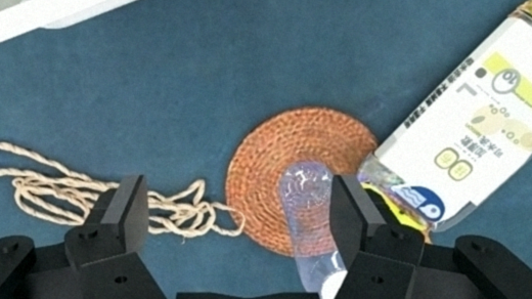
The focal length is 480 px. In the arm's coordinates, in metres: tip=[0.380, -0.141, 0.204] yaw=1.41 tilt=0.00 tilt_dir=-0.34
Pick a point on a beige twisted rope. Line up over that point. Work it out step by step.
Beige twisted rope: at (77, 194)
Going straight down, the gripper lands at: (231, 58)
Offset right in the picture ≈ -0.152 m
Offset up in the picture ≈ -0.133 m
Picture right, in the arm's axes = (cos(yaw), sin(yaw)) = (cos(1.41), sin(1.41)) = (0.160, 0.987)
Picture up, in the arm's axes = (-sin(yaw), cos(yaw)) = (-0.987, 0.160)
Move = offset right × picture right + offset up × picture up = -0.152 × (0.160, 0.987) + (-0.133) × (-0.987, 0.160) = (0.107, -0.171) m
Goal = tip + move = (0.380, -0.141) + (0.107, -0.171) = (0.487, -0.312) m
Distance to move = √(0.107² + (-0.171)²) = 0.202 m
Lined up before moving (within 0.02 m)? 0.202 ≥ 0.02, so no
